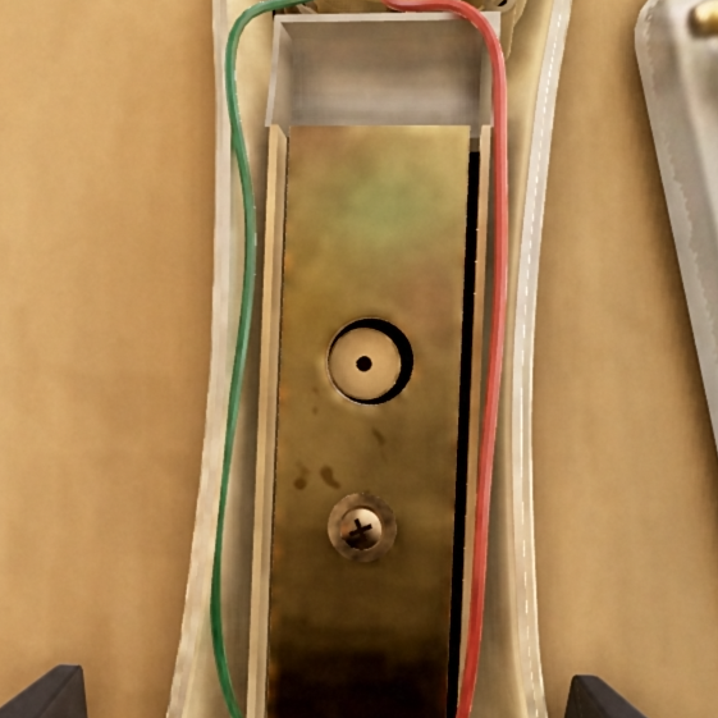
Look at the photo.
Prompt: Is the spot at pixel (182,251) located more distant from the camera compared to the spot at pixel (402,325)?
A) Yes
B) No
Response: A)

Prompt: Guess how far the spot at pixel (471,405) is from the lens.
A) 452 millimeters
B) 100 millimeters
C) 213 millimeters
D) 961 millimeters
Response: B)

Prompt: Please determine how far apart the spot at pixel (40,684) and the spot at pixel (508,447) are.
A) 61 millimeters
B) 116 millimeters
Response: A)

Prompt: The spot at pixel (508,447) vs the spot at pixel (74,607): is the first one farther from the camera?
A) No
B) Yes
Response: A)

Prompt: What distance is the spot at pixel (40,684) from the camera at?
A) 96 millimeters
B) 31 millimeters
C) 54 millimeters
Response: A)

Prompt: Estimate the true distance between the spot at pixel (402,325) and the spot at pixel (182,251).
A) 35 millimeters
B) 59 millimeters
C) 21 millimeters
Response: B)

